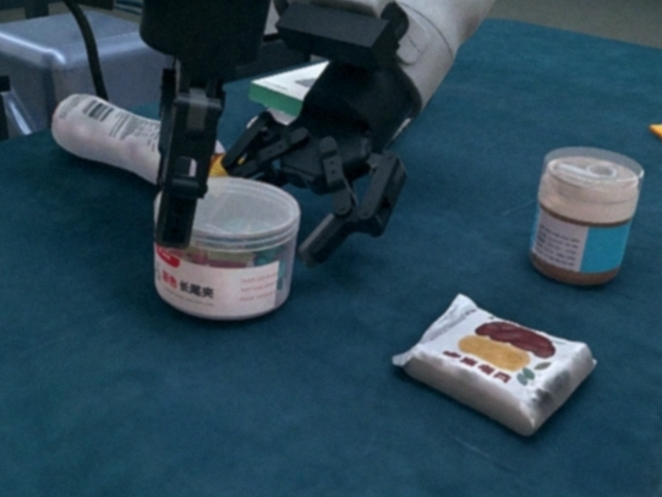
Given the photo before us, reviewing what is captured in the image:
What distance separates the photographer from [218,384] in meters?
0.491

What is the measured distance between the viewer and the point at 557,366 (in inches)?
18.89

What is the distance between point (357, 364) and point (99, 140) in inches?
14.43

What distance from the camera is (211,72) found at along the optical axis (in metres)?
0.472

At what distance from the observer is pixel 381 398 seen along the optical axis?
48.7 centimetres

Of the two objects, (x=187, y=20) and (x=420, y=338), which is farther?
(x=420, y=338)

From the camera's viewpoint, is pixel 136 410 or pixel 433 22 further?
pixel 433 22

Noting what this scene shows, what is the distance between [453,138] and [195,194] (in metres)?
0.484

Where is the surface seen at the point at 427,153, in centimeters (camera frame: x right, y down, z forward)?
(10.1, -10.0, 85.1)

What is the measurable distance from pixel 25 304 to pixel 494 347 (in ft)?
1.053

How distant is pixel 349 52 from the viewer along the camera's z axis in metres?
0.568

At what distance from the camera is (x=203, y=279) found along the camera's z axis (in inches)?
20.68

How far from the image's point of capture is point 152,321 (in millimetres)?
549

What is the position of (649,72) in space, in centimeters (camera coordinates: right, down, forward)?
(45.9, -25.3, 117.4)

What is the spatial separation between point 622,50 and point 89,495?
114.0 centimetres

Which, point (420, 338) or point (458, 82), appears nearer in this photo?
point (420, 338)

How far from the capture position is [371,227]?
1.849 feet

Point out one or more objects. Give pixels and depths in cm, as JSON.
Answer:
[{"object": "white snack packet", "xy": [504, 355], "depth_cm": 48.9}, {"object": "white bottle", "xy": [93, 131], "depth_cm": 74.6}, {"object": "jar", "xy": [554, 256], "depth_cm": 61.1}]
